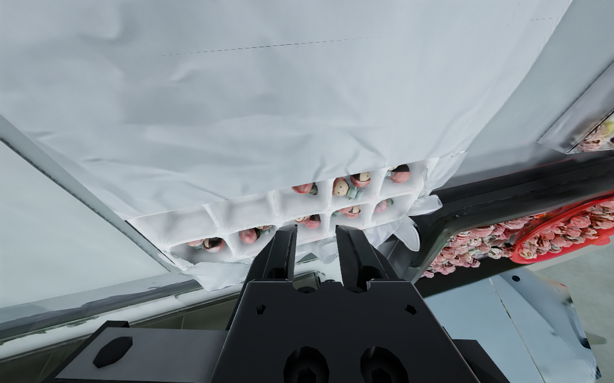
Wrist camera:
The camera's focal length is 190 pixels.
gripper move toward the pink haired figurine at (342,191):
2.7cm to the right, then 0.7cm up, then 5.2cm forward
the surface at (601,46) side-to-side offset from the fingertips:
24.4cm to the right
the surface at (397,116) distance along gripper axis:
2.1cm
the surface at (219,266) separation from fingertips:
11.3cm
fingertip advance needed to reach the surface at (601,46):
8.1cm
the surface at (397,116) offset left or right of the jaws:
5.3cm to the right
